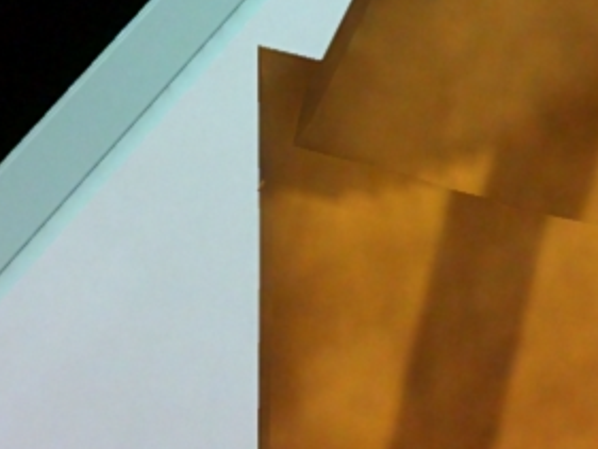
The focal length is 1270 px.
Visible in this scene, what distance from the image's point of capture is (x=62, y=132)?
0.510 m

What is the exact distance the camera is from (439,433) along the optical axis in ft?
0.299

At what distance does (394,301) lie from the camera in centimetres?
9.2

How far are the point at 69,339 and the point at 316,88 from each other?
391 mm

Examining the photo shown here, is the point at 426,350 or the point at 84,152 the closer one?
the point at 426,350

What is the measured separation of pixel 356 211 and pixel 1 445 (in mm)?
394

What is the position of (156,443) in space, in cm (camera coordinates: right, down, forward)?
(-5.4, 8.3, 48.2)

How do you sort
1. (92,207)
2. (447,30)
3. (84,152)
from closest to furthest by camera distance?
(447,30), (92,207), (84,152)

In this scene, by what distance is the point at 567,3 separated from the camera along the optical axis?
89 mm

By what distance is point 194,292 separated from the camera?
486 millimetres

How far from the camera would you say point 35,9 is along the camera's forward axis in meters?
0.514

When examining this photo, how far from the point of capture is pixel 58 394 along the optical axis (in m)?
0.469

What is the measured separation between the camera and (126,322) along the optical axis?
0.477m

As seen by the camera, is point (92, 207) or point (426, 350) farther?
point (92, 207)

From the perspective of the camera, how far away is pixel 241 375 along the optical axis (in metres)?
0.494

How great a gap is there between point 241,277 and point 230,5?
0.393 feet

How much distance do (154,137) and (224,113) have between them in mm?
29

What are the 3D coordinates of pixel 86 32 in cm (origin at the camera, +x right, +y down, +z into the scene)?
(-8.7, -7.8, 52.2)

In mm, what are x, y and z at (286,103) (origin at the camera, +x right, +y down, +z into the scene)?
(-1, -9, 92)

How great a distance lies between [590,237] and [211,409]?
16.02 inches

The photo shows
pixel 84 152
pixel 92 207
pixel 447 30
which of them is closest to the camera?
pixel 447 30

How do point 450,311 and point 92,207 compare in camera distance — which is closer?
point 450,311

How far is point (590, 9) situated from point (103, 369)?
402 millimetres
